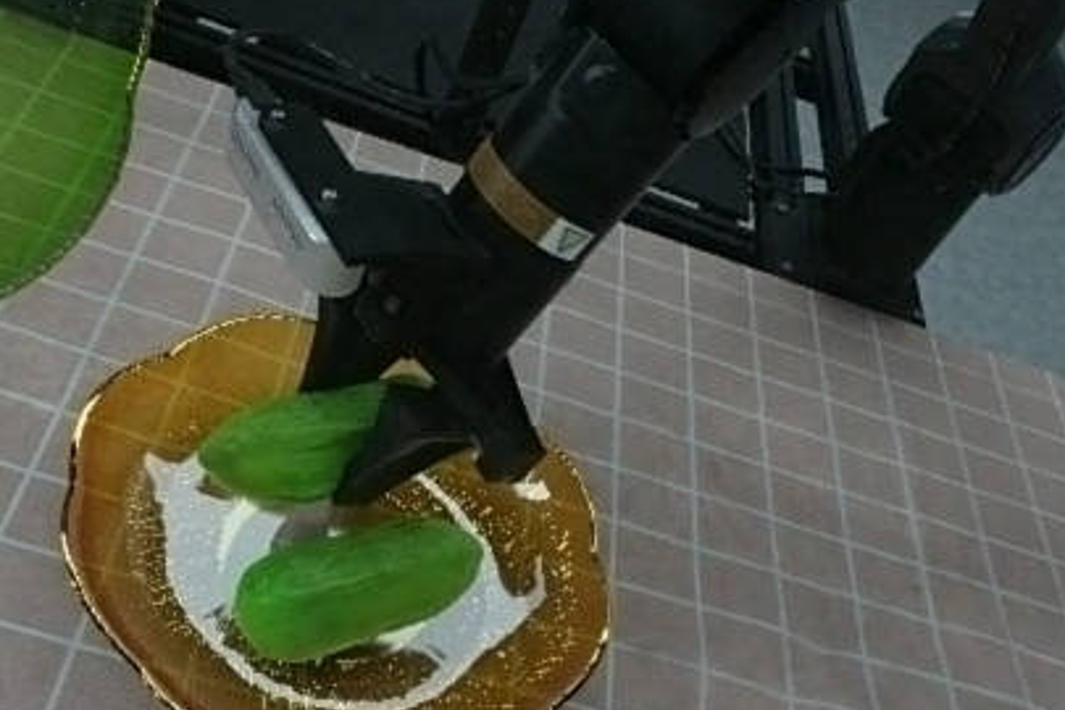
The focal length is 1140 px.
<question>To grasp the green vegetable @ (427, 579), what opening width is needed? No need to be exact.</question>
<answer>Approximately 5cm</answer>
